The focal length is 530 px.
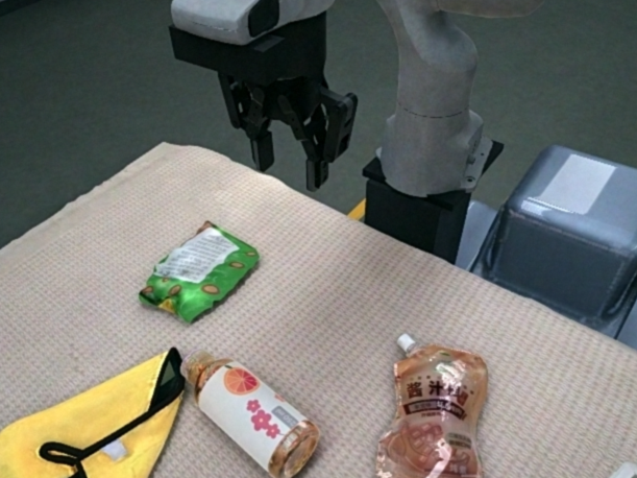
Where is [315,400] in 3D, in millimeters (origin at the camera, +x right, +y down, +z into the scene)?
(-4, 192, 636)

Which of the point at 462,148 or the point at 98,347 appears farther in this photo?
the point at 462,148

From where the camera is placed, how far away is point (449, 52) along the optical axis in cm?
74.7

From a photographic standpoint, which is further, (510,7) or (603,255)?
(603,255)

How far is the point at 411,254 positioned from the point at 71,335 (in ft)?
1.626

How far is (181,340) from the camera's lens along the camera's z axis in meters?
0.701

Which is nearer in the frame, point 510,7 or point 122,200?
point 510,7

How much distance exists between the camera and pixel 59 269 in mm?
797

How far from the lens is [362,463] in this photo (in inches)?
22.87

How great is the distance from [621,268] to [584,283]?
6.4cm

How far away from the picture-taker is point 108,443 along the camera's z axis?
56.7 centimetres

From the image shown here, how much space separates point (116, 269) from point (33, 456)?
1.024 ft

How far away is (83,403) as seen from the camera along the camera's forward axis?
1.951 ft

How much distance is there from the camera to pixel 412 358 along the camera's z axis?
2.170ft

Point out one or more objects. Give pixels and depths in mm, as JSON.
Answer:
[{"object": "brown pouch", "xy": [418, 455], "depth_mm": 571}, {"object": "green snack packet", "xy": [188, 267], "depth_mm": 747}]

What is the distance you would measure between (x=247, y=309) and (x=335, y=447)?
22.7 cm

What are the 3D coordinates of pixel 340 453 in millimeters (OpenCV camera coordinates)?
(24, 236, 589)

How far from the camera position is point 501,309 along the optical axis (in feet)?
2.393
